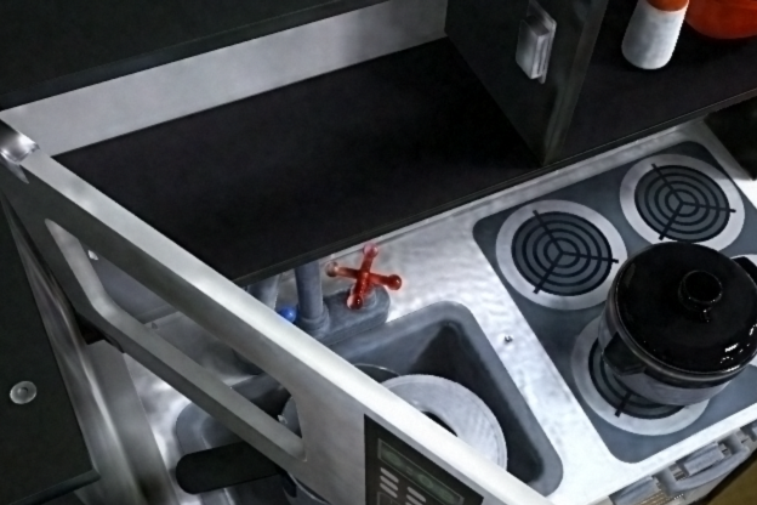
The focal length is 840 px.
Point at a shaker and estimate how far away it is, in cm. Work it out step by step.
Pixel: (638, 45)
Edges: (629, 22), (677, 38)
Span in the image = √((677 − 629)² + (38 − 22)²) = 51 px
Physical span ≈ 3.3 cm
Depth = focal length × physical span / span in the image = 840 × 3.3 / 51 = 54.4 cm
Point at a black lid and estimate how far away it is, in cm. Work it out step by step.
Pixel: (684, 329)
Edges: (637, 254), (744, 362)
Span in the image = √((744 − 637)² + (362 − 254)²) = 152 px
Physical span ≈ 11.6 cm
Depth = focal length × physical span / span in the image = 840 × 11.6 / 152 = 64.1 cm
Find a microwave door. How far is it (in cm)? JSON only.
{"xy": [151, 319], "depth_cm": 39.2}
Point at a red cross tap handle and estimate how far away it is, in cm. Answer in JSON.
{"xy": [329, 270], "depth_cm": 64.3}
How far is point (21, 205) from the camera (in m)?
0.344
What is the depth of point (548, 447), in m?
0.651
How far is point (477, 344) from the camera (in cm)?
68.9
